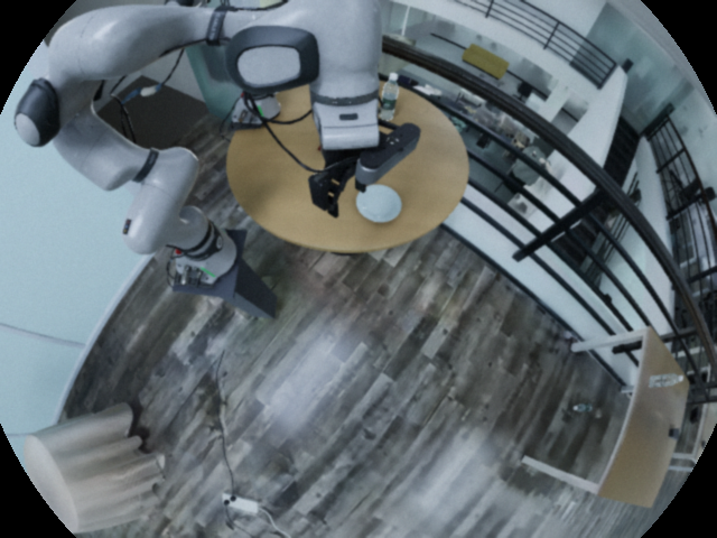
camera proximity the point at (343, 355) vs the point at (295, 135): the point at (295, 135)
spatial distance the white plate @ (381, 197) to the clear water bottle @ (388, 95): 45.0 centimetres
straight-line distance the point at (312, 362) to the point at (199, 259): 98.0 centimetres
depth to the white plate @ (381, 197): 90.9 centimetres
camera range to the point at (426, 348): 150.3 centimetres
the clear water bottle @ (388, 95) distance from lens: 92.1 centimetres
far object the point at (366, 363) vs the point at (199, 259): the point at (366, 363)
